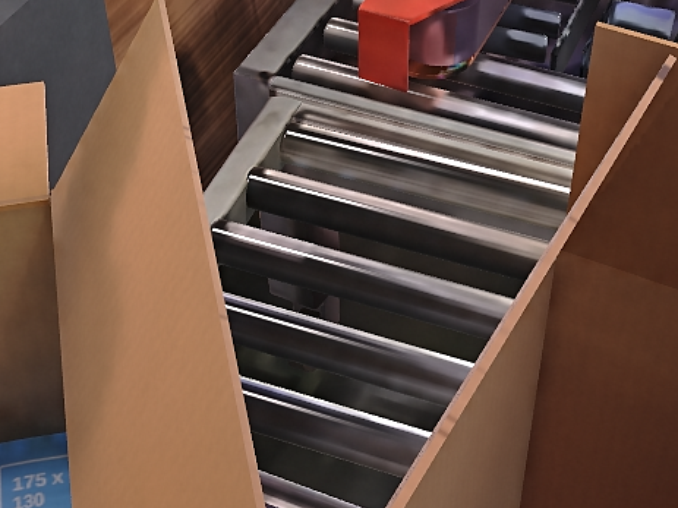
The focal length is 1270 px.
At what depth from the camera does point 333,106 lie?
4.020 feet

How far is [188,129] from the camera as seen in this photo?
1.701 ft

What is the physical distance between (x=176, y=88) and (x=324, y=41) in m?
0.810

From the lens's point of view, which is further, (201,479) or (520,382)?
(520,382)

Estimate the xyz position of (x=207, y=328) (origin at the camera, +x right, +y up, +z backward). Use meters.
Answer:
(-0.046, -0.026, -0.446)

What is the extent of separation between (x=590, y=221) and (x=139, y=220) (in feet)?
0.702

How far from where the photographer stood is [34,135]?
710mm

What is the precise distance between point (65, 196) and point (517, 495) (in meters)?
0.319

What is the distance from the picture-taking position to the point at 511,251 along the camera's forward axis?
108.5 centimetres

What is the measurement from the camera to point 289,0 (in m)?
1.651

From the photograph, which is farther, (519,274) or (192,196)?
(519,274)

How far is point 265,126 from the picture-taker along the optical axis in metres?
1.203

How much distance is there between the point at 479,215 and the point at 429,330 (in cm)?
45.3

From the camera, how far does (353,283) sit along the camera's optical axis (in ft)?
3.513

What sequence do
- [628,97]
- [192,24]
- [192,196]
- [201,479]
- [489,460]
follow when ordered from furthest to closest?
[192,24] → [489,460] → [628,97] → [192,196] → [201,479]

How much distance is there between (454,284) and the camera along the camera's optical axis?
105.6 centimetres

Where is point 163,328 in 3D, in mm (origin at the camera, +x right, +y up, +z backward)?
(-66, -28, -480)

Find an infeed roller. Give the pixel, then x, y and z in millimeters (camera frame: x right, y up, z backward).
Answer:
(340, 270), at (1, -14, -1075)
